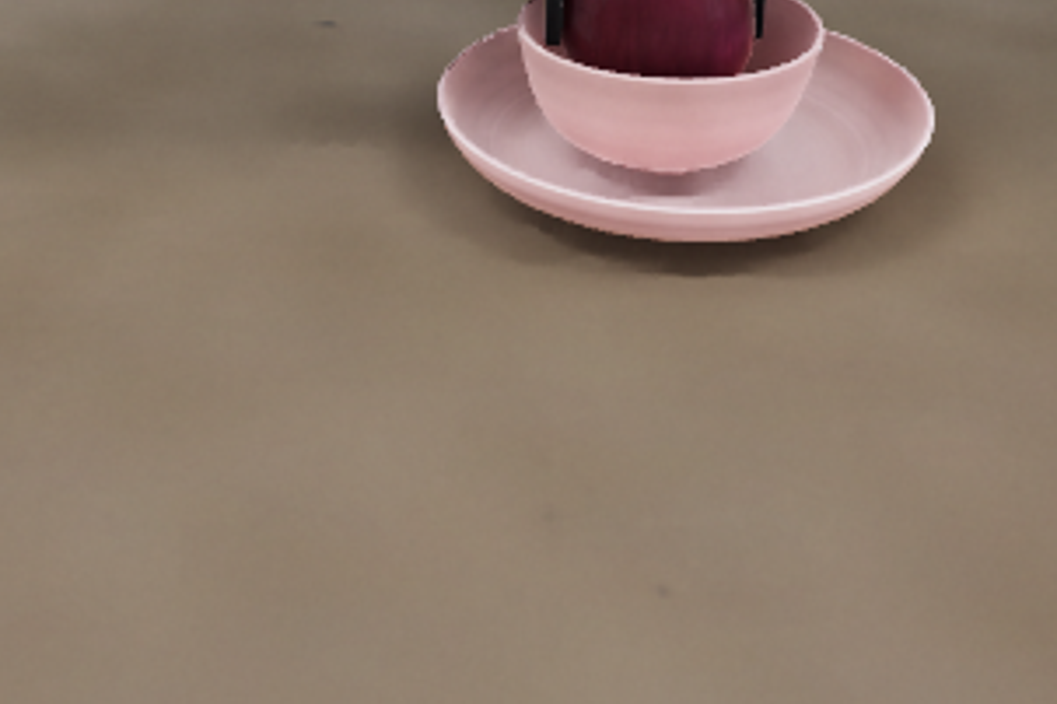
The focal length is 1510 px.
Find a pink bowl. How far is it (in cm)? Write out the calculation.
Location: (656, 141)
Edge pixels: (532, 86), (808, 77)
Size in the image = √((808 − 532)² + (86 − 77)²) = 276 px
Real size ≈ 10.4 cm
Depth = focal length × real size / size in the image = 1510 × 10.4 / 276 = 56.9 cm
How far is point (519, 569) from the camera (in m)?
0.42
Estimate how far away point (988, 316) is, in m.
0.52
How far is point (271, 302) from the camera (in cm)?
54.0
